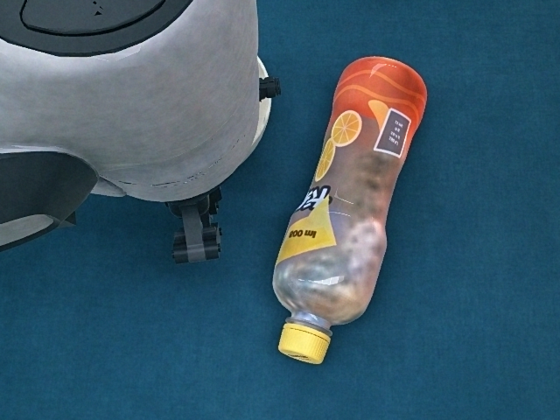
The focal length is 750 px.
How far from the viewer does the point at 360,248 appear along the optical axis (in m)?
0.48

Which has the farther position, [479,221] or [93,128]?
[479,221]

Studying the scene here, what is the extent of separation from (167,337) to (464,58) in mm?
316

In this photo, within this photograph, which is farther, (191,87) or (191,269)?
(191,269)

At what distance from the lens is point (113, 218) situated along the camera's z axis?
1.814ft

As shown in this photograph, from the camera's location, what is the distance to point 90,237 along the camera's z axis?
548 mm

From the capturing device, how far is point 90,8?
172 millimetres

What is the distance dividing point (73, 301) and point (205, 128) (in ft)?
1.07

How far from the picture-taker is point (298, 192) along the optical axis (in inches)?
21.97

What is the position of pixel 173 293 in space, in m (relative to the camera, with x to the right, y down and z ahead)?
(-0.076, 0.059, 0.533)

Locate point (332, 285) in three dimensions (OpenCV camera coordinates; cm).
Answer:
(3.2, 4.7, 46.7)

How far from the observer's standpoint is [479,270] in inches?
21.10

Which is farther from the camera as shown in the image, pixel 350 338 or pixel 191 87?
pixel 350 338

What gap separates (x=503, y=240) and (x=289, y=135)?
177 millimetres

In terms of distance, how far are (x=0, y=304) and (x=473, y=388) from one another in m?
0.34

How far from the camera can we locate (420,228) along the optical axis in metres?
0.55

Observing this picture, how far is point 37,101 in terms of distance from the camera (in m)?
0.19
